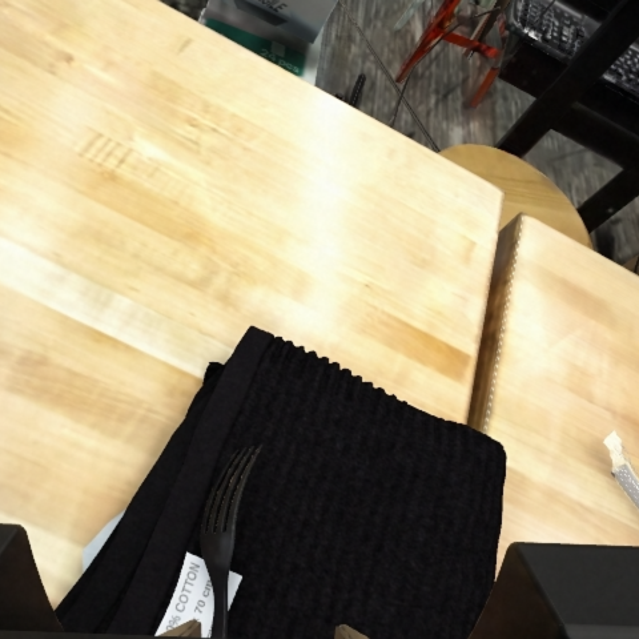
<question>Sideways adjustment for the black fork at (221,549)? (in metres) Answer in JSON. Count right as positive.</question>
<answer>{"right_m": -0.024}</answer>
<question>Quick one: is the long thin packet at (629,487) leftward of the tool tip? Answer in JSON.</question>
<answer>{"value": false}</answer>
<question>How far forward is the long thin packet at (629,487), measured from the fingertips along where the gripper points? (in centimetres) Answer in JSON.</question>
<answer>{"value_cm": 22.1}</answer>
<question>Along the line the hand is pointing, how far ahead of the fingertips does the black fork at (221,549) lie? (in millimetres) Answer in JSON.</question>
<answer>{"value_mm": 92}</answer>
